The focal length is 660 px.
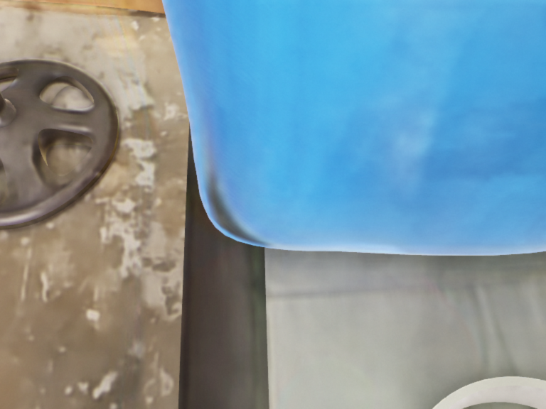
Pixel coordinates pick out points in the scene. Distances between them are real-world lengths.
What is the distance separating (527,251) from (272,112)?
0.126 meters

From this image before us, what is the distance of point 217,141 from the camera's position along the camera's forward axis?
208 millimetres

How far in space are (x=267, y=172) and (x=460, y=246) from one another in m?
0.084

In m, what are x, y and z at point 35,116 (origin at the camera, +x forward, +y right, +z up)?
(1.292, -0.467, 0.173)

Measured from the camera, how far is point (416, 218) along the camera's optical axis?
22.7 centimetres

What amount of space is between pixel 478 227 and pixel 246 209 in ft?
0.269

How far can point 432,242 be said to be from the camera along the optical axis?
9.54 inches

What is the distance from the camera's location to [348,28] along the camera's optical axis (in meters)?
0.150

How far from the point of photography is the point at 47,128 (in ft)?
4.230

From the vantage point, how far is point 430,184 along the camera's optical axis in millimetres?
208

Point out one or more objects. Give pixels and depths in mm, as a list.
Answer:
- stand fan [27, 128]: 1277 mm

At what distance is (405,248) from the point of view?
24.8 cm

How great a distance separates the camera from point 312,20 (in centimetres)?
14.9

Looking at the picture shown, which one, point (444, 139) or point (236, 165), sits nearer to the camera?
point (444, 139)

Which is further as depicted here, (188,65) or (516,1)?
(188,65)

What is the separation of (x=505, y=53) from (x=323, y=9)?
0.044 meters

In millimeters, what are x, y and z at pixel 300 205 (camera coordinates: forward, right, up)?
(219, 9, 0)

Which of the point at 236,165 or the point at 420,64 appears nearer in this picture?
the point at 420,64
